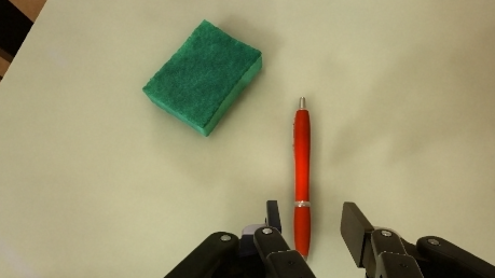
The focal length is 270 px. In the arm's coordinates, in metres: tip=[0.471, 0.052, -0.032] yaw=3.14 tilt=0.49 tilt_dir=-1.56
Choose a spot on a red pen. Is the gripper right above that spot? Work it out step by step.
Red pen: pixel (303, 195)
Spot straight below the gripper: (300, 215)
Offset right in the picture ≈ 0.002 m
Offset up in the picture ≈ 0.015 m
Picture right, in the arm's axes = (cos(yaw), sin(yaw)) = (cos(3.14), sin(3.14)) = (-1.000, 0.002)
Picture up, in the arm's axes = (-sin(yaw), cos(yaw)) = (-0.002, -1.000)
Move = offset right * picture right + offset up * picture up = 0.002 * (-1.000, 0.002) + 0.015 * (-0.002, -1.000) = (-0.002, -0.015) m
Target = tip + move = (0.471, 0.052) + (-0.002, -0.015) = (0.469, 0.037) m
Distance to move = sqrt((-0.002)^2 + (-0.015)^2) = 0.015 m
Lined up (within 0.02 m)? 0.015 < 0.02, so yes
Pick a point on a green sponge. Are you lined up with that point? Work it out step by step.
Green sponge: pixel (195, 73)
Spot straight below the gripper: (300, 215)
Offset right in the picture ≈ -0.083 m
Offset up in the picture ≈ 0.107 m
Picture right, in the arm's axes = (cos(yaw), sin(yaw)) = (cos(3.14), sin(3.14)) = (-1.000, 0.002)
Picture up, in the arm's axes = (-sin(yaw), cos(yaw)) = (-0.002, -1.000)
Move = offset right * picture right + offset up * picture up = -0.083 * (-1.000, 0.002) + 0.107 * (-0.002, -1.000) = (0.083, -0.107) m
Target = tip + move = (0.471, 0.052) + (0.083, -0.107) = (0.554, -0.055) m
Distance to move = sqrt(0.083^2 + (-0.107)^2) = 0.135 m
Lined up (within 0.02 m)? 0.135 >= 0.02, so no
